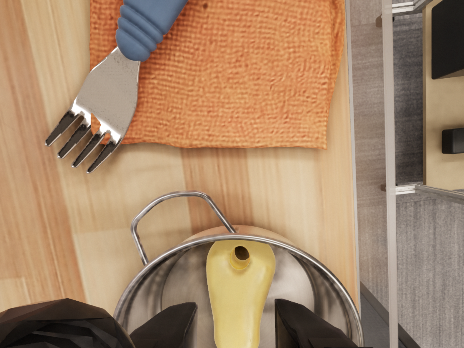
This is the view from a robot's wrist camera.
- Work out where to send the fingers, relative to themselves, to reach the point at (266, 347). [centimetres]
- right by 1.5 cm, down by 1.9 cm, forward by 1.9 cm
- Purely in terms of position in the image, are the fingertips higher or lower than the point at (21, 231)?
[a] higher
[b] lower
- b
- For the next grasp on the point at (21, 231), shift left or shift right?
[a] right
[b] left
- b
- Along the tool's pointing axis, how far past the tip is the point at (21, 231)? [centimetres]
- 0.7 cm
